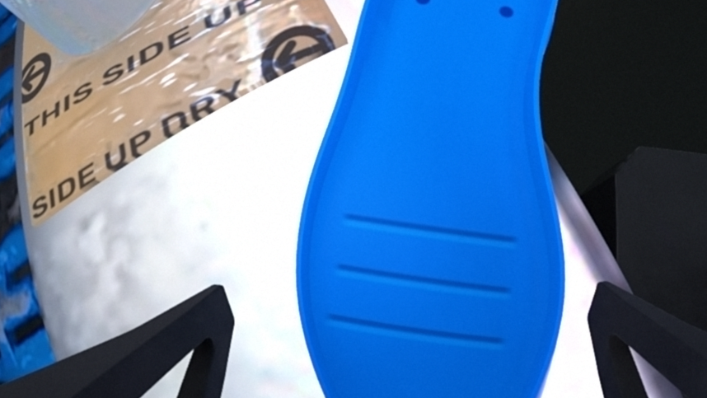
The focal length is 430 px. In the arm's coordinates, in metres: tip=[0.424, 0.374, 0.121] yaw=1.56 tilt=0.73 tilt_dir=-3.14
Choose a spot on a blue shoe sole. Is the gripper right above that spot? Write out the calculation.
Blue shoe sole: pixel (464, 353)
Where the gripper would land: (412, 304)
Offset right in the picture ≈ 0.016 m
Offset up in the picture ≈ -0.016 m
Picture right, in the arm's axes = (cos(yaw), sin(yaw)) = (cos(1.56), sin(1.56)) = (0.011, 1.000)
Picture up, in the arm's axes = (-sin(yaw), cos(yaw)) = (-1.000, 0.011)
Move = offset right × picture right + offset up × picture up = 0.016 × (0.011, 1.000) + (-0.016) × (-1.000, 0.011) = (0.016, 0.016) m
Target = tip + move = (0.424, 0.374) + (0.016, 0.016) = (0.440, 0.390) m
Distance to move = √(0.016² + 0.016²) = 0.023 m
Lined up (within 0.02 m)? 0.023 ≥ 0.02, so no
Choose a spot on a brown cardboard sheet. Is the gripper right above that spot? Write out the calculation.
Brown cardboard sheet: pixel (236, 0)
Where the gripper would land: (412, 304)
Offset right in the picture ≈ -0.081 m
Offset up in the picture ≈ 0.133 m
Picture right, in the arm's axes = (cos(yaw), sin(yaw)) = (cos(1.56), sin(1.56)) = (0.011, 1.000)
Picture up, in the arm's axes = (-sin(yaw), cos(yaw)) = (-1.000, 0.011)
Move = offset right × picture right + offset up × picture up = -0.081 × (0.011, 1.000) + 0.133 × (-1.000, 0.011) = (-0.134, -0.080) m
Target = tip + move = (0.424, 0.374) + (-0.134, -0.080) = (0.290, 0.294) m
Distance to move = √((-0.134)² + (-0.080)²) = 0.156 m
Lined up (within 0.02 m)? 0.156 ≥ 0.02, so no
